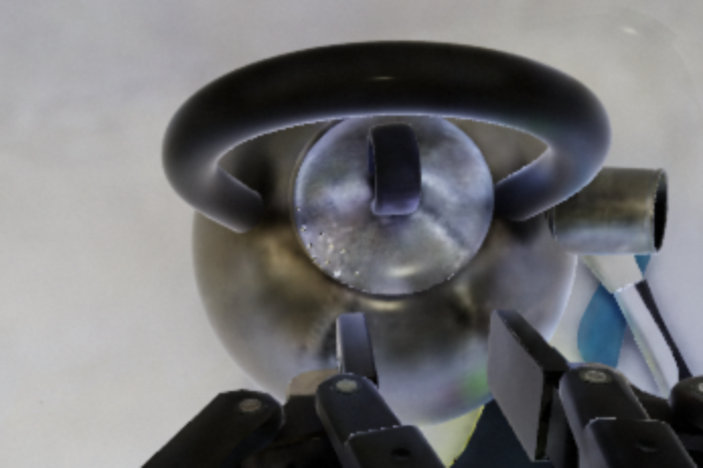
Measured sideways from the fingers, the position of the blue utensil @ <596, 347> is 13.2cm right.
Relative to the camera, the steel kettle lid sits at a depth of 24.1cm.
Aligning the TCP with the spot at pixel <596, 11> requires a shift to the right.
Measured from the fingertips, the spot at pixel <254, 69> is 8.2cm away.
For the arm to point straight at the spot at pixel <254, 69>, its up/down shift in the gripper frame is 6.8cm up.
